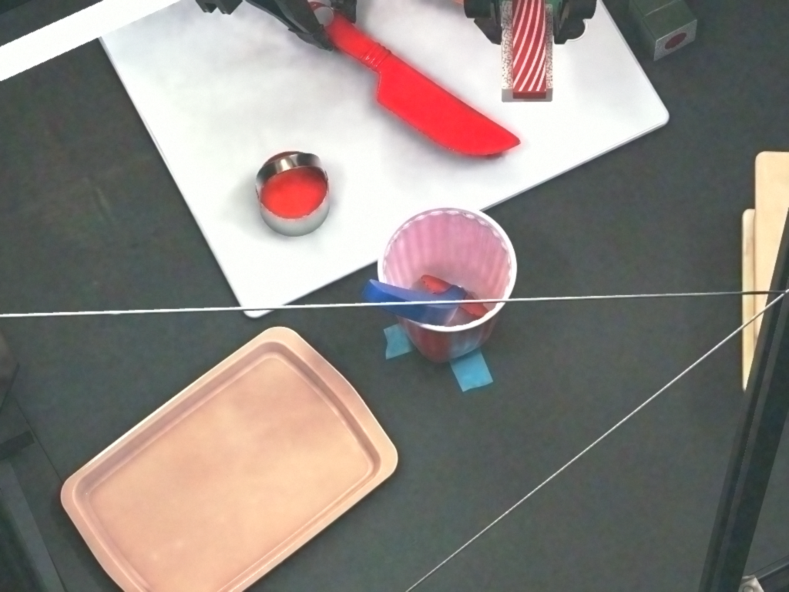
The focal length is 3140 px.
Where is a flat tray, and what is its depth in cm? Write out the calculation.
Location: (168, 483)
Edge pixels: (105, 572), (351, 385)
Size in pixels = sqrt((351 - 105)^2 + (572 - 385)^2) = 309 px
Actual size ≈ 22.7 cm
Depth = focal length * actual size / size in pixels = 3140 * 22.7 / 309 = 230.7 cm
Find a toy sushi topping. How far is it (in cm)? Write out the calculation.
Location: (531, 48)
Edge pixels: (512, 49), (545, 49)
Size in pixels = 545 - 512 = 33 px
Actual size ≈ 2.3 cm
Depth = focal length * actual size / size in pixels = 3140 * 2.3 / 33 = 218.8 cm
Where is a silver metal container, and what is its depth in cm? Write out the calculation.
Location: (301, 227)
Edge pixels: (292, 151), (292, 236)
Size in pixels = 236 - 151 = 85 px
Actual size ≈ 6.4 cm
Depth = focal length * actual size / size in pixels = 3140 * 6.4 / 85 = 236.4 cm
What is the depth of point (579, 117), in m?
2.401
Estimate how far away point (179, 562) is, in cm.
227.3
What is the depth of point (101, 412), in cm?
232.2
